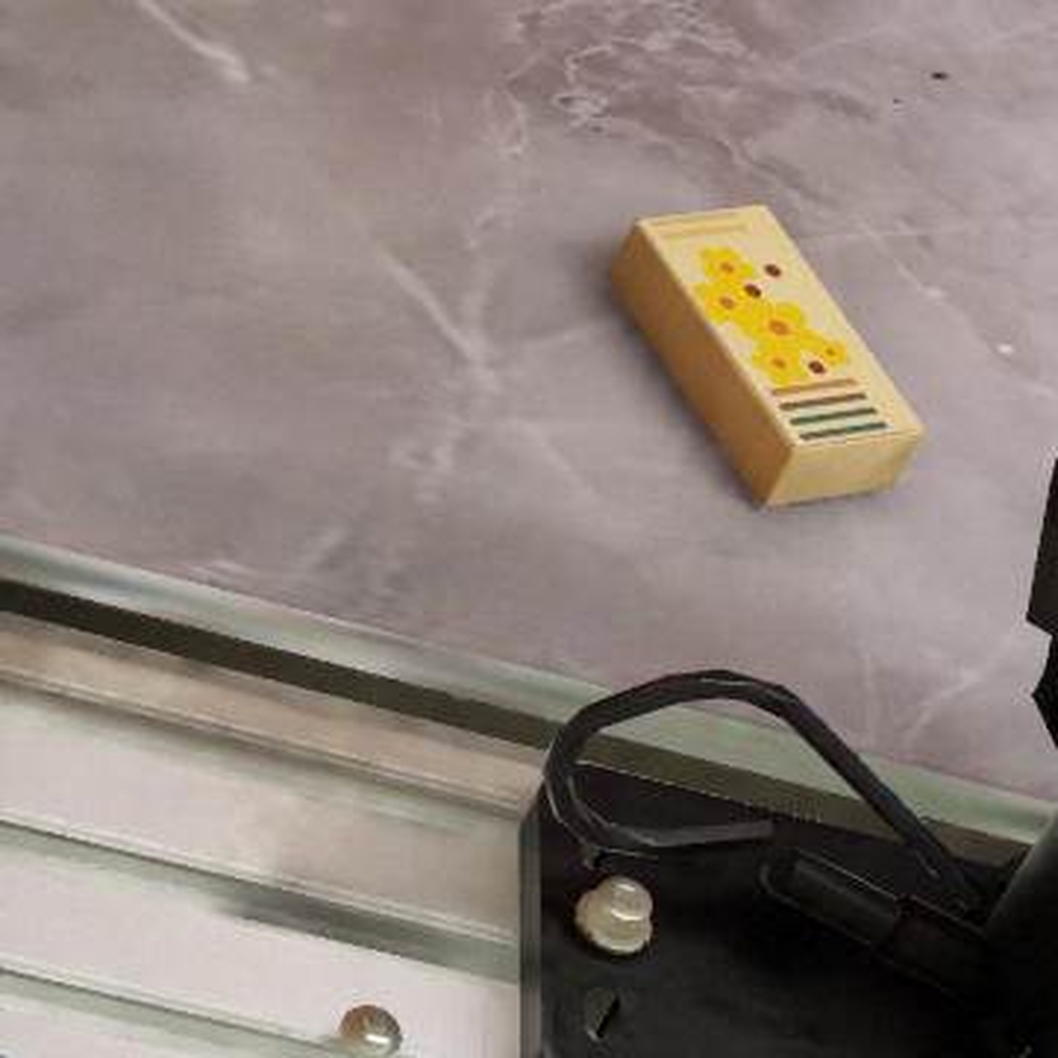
The yellow patterned small block at column 700, row 310 length?
A. 225 mm
B. 60 mm
C. 116 mm
D. 433 mm
Answer: B
Guess how far the yellow patterned small block at column 700, row 310 is from the lens.
A. 1033 mm
B. 1997 mm
Answer: A
